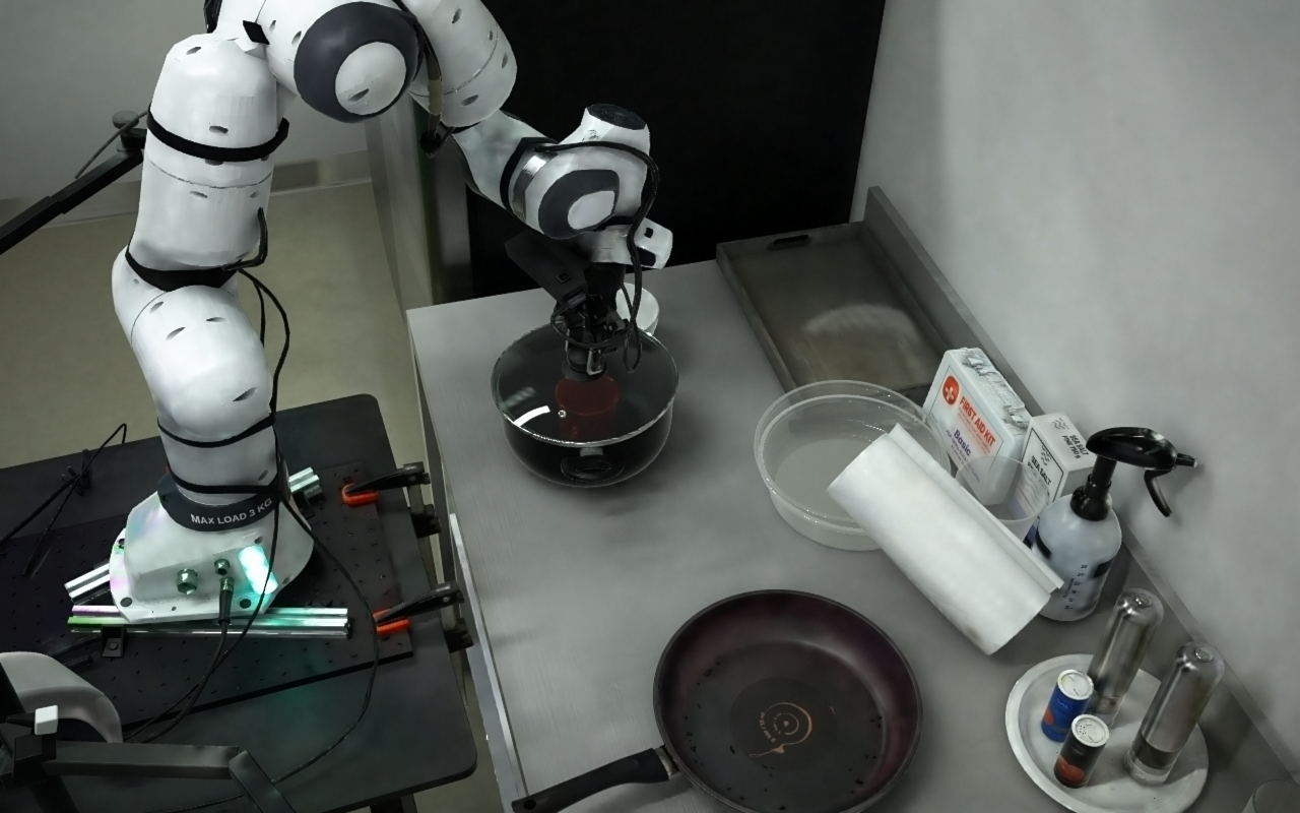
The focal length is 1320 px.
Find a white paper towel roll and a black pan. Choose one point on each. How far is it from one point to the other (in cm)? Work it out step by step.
White paper towel roll: pixel (934, 524), depth ~ 160.2 cm
Black pan: pixel (722, 711), depth ~ 157.5 cm
Offset across the image ~ 33.9 cm
Depth offset = 160.2 - 157.5 = 2.7 cm
Distance = sqrt(offset across the image**2 + depth offset**2) = sqrt(33.9**2 + 2.7**2) = 34.0 cm
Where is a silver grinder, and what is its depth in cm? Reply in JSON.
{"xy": [1147, 766], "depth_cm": 149.6}
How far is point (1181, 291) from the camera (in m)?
1.486
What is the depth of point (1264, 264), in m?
1.347
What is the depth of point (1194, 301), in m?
1.466
